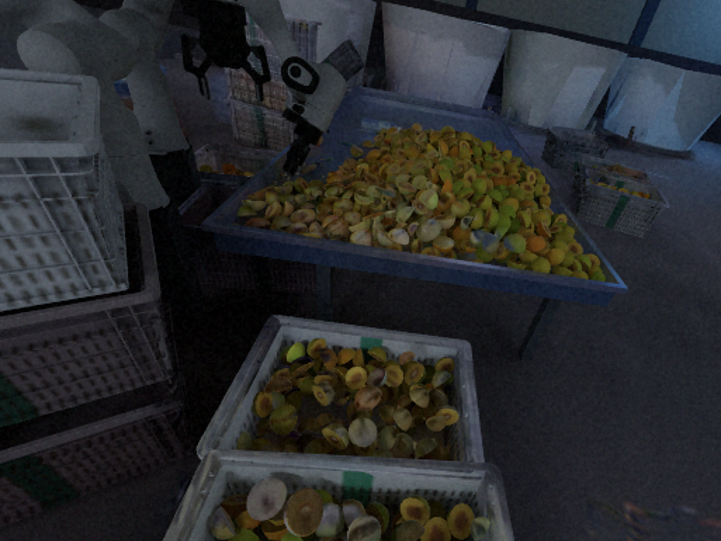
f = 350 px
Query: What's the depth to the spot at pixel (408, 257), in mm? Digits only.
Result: 893
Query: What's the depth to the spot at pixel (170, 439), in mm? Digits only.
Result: 864
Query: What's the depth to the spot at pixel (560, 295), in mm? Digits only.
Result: 886
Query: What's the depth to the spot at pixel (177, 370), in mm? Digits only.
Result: 842
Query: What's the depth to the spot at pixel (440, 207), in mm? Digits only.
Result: 991
